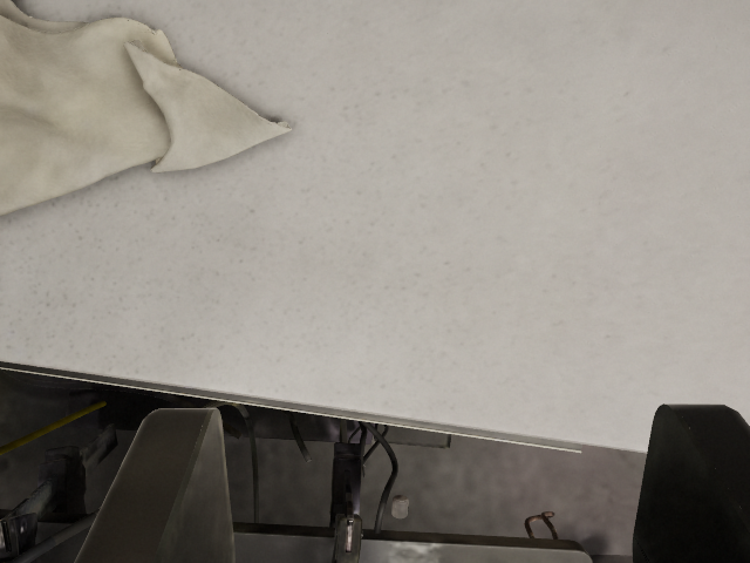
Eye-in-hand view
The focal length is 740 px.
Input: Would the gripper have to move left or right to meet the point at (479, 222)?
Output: The answer is right.
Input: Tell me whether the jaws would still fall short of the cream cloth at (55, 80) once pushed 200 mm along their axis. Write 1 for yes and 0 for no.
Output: 1
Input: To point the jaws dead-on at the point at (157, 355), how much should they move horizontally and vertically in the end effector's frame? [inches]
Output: To line the gripper up with the point at (157, 355) in its own frame, it should move 5.4 in to the left and 6.9 in down.
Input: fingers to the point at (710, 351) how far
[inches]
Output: Looks like 17.4 in.
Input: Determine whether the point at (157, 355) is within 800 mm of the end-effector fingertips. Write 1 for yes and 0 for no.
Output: 1
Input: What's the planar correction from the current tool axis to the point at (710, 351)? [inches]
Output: Shift 8.1 in to the right and 7.1 in down.
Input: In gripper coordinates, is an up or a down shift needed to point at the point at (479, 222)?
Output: For pointing at the point at (479, 222), the required vertical shift in the gripper's own frame is down.
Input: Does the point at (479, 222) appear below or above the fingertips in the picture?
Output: The point at (479, 222) appears above the fingertips in the picture.
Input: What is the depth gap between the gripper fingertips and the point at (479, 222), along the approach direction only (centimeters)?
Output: Roughly 36.7 cm.
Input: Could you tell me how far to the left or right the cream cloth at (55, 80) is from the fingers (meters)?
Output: About 0.184 m to the left.
